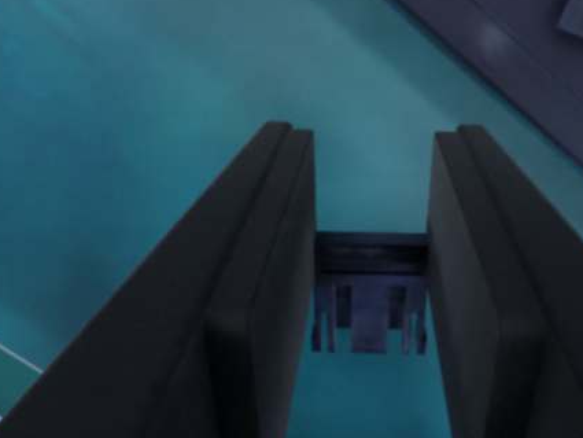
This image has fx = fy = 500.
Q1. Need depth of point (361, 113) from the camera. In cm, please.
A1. 12.1

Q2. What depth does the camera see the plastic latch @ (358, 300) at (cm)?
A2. 7.7

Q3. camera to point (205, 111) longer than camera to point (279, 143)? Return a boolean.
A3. True

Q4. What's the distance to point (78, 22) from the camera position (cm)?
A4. 12.3

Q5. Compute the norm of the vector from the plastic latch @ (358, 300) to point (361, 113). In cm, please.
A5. 5.9

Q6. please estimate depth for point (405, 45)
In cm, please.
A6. 11.3

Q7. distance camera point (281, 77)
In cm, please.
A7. 12.0

